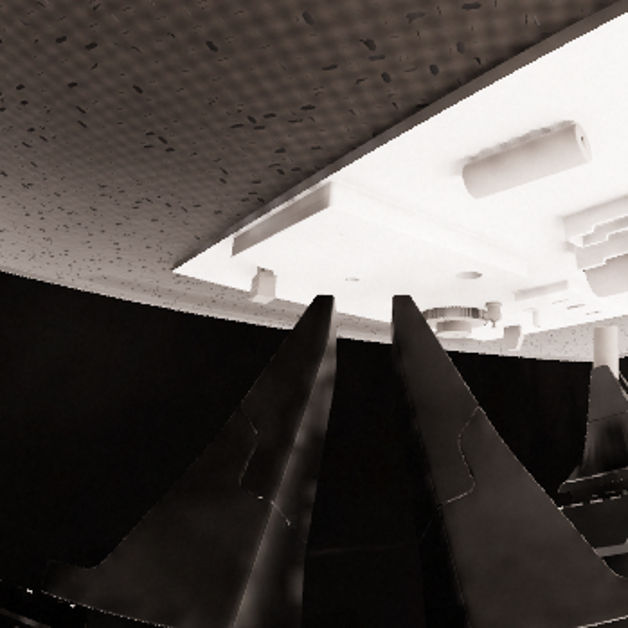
For this image, determine the depth of pixel 337,265. Answer: 292 millimeters.
Report the depth value at pixel 18,101. Answer: 180 millimeters or so.
distance from pixel 18,101 to pixel 342,2? Answer: Around 149 millimeters.
Judging by depth only, is pixel 342,2 nearer to the viewer than pixel 116,238? Answer: yep
